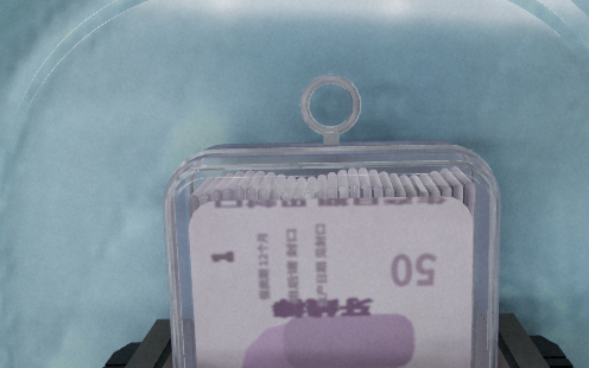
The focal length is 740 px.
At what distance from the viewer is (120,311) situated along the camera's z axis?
17.6 centimetres

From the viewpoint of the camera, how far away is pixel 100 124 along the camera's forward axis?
0.167 m

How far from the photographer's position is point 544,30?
0.158 meters

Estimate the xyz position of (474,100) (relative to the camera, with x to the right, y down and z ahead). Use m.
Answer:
(0.040, -0.019, 0.162)

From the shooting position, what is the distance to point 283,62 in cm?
16.2

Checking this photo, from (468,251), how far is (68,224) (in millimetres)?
94

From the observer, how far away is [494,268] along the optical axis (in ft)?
0.413

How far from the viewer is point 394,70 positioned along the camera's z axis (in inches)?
6.36

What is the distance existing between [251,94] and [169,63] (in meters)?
0.019

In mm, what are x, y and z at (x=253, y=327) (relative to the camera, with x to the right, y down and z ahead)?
(-7, 25, 130)

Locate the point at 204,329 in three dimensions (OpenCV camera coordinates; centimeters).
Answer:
(-1.6, 2.6, 13.0)

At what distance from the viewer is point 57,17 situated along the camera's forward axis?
0.537ft

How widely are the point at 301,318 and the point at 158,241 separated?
5.5cm

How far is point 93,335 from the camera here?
0.177 meters

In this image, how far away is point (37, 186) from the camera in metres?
0.171
